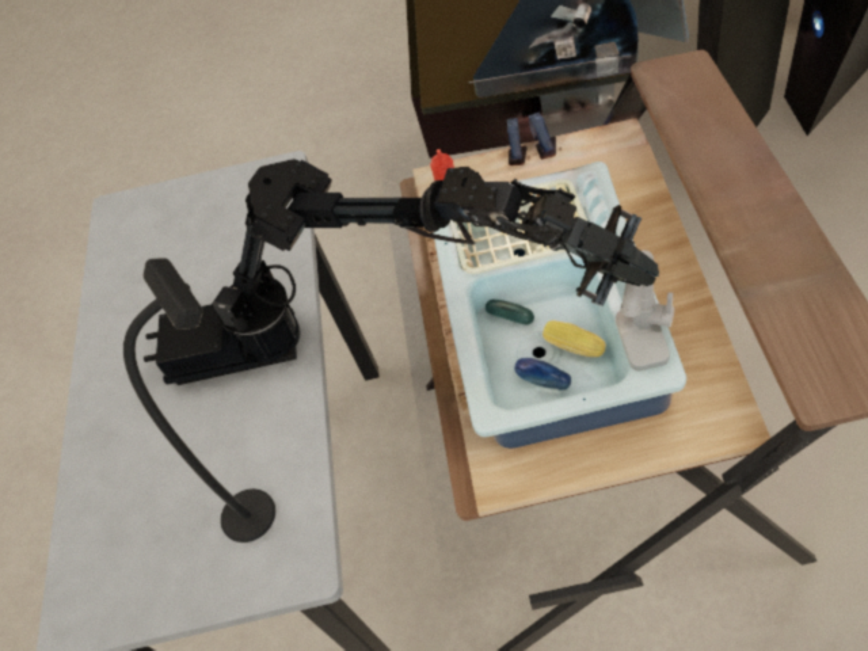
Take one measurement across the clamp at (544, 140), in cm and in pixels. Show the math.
Real span ~ 7.7 cm
Opposite edges: (536, 112), (550, 157)
Span in the image = sqrt((550 - 536)**2 + (157 - 112)**2) = 47 px
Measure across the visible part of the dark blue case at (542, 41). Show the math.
Real span ~ 28.7 cm
Opposite edges: (488, 51), (637, 26)
Span in the image = sqrt((637 - 488)**2 + (51 - 26)**2) = 151 px
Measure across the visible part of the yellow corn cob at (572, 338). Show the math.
Real span ~ 8.4 cm
Opposite edges: (545, 326), (603, 352)
Span in the image = sqrt((603 - 545)**2 + (352 - 326)**2) = 64 px
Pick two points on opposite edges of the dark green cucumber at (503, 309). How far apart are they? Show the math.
Real span ~ 7.0 cm
Opposite edges: (485, 304), (534, 318)
Span in the image = sqrt((534 - 485)**2 + (318 - 304)**2) = 51 px
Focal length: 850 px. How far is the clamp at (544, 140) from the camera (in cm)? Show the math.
Depth = focal length * real span / span in the image = 850 * 7.7 / 47 = 139.3 cm
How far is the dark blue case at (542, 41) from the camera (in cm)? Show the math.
Depth = focal length * real span / span in the image = 850 * 28.7 / 151 = 161.6 cm
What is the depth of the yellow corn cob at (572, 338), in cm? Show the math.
Depth = focal length * real span / span in the image = 850 * 8.4 / 64 = 111.6 cm
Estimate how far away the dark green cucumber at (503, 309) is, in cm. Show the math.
Depth = focal length * real span / span in the image = 850 * 7.0 / 51 = 116.7 cm
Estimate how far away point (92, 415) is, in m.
1.227
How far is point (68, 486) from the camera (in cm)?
116.6
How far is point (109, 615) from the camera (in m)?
1.056
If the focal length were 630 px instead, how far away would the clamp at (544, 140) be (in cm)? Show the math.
Depth = focal length * real span / span in the image = 630 * 7.7 / 47 = 103.2 cm
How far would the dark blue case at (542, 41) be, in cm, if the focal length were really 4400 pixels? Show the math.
Depth = focal length * real span / span in the image = 4400 * 28.7 / 151 = 836.3 cm
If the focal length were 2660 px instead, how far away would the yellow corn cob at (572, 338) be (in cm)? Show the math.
Depth = focal length * real span / span in the image = 2660 * 8.4 / 64 = 349.1 cm
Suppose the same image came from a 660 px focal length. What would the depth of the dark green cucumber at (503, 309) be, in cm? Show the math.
Depth = focal length * real span / span in the image = 660 * 7.0 / 51 = 90.6 cm
